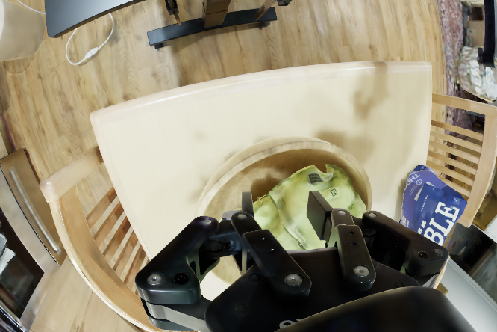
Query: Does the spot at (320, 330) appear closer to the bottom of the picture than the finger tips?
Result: Yes.
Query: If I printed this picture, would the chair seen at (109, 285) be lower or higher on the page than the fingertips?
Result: The chair seen at (109, 285) is lower in the picture.
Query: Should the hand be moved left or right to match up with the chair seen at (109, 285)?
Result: It's left for the chair seen at (109, 285).
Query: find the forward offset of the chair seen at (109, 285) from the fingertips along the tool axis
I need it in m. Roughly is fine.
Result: Around 0.13 m forward.
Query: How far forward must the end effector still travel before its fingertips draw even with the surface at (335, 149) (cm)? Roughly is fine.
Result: 10 cm ahead.
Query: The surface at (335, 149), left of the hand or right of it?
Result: right
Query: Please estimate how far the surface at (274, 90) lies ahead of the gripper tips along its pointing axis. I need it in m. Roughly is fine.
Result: About 0.22 m along the axis.
